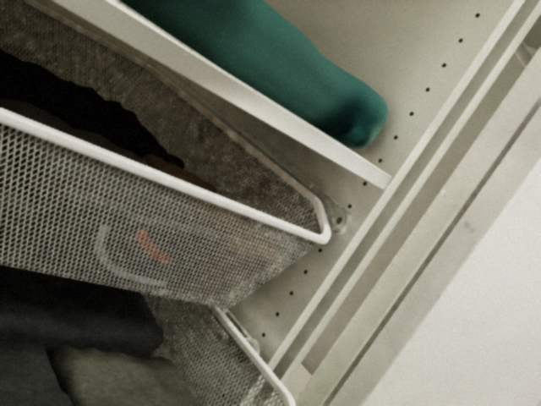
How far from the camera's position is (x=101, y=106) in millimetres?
851

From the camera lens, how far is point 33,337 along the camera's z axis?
622mm

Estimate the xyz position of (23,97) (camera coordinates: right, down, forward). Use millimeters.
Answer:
(-272, -116, 640)

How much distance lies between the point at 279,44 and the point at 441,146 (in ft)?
0.84

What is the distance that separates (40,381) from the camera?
21.47 inches

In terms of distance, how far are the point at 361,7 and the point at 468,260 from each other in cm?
35.5

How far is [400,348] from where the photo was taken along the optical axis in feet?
2.17

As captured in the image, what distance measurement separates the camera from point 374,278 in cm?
151.0

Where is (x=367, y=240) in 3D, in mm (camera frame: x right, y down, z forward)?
(116, 45, 700)

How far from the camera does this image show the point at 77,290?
72.5 centimetres

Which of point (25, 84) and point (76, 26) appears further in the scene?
point (76, 26)

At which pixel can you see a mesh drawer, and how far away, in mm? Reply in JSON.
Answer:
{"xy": [95, 154], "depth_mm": 428}

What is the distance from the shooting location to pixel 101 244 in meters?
0.52

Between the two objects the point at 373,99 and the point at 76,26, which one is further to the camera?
the point at 76,26

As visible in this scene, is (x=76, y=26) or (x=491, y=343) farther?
(x=76, y=26)

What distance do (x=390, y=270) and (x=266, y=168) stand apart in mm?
209

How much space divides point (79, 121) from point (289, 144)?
10.54 inches

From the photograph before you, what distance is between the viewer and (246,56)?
0.50 metres
